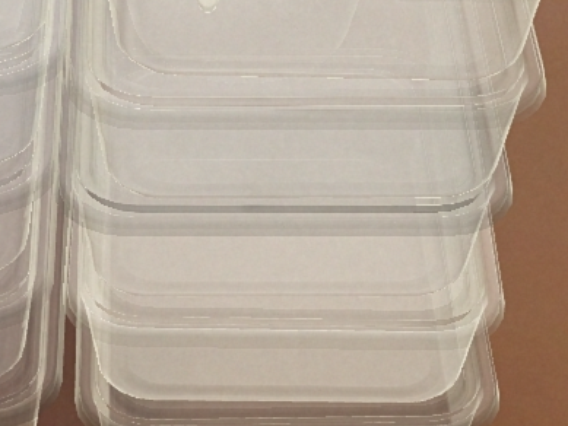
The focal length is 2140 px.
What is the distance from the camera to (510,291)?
0.68 metres

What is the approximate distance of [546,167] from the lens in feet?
2.40

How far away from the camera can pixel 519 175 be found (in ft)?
2.39

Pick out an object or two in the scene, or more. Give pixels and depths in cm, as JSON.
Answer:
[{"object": "clear plastic box", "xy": [275, 156], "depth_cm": 52.6}]

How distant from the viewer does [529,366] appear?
657 millimetres

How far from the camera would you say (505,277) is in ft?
2.26
